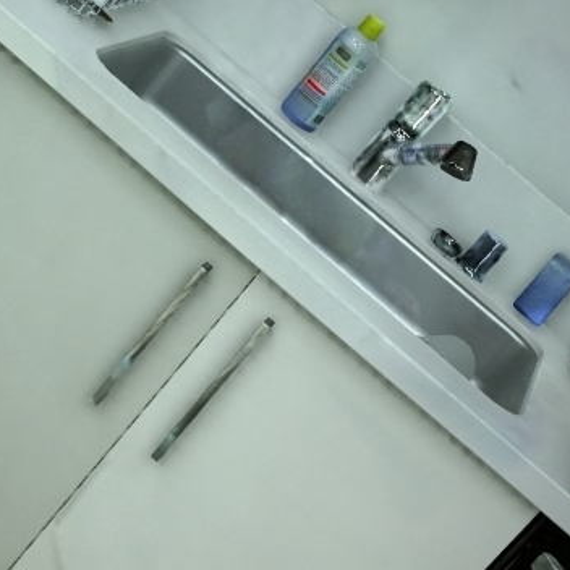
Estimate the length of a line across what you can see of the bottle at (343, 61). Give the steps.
Real span ≈ 20.0 cm
Edges: (293, 122), (378, 19)
Apparent span = √((378 - 293)² + (122 - 19)²) = 134 px
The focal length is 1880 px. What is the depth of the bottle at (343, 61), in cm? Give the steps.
Distance = focal length · real span / apparent span = 1880 · 20.0 / 134 = 280.6 cm
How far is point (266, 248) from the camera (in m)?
2.305
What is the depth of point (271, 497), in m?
2.391
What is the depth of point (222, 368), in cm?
237.9
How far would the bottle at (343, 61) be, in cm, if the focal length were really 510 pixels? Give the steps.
Distance = focal length · real span / apparent span = 510 · 20.0 / 134 = 76.1 cm
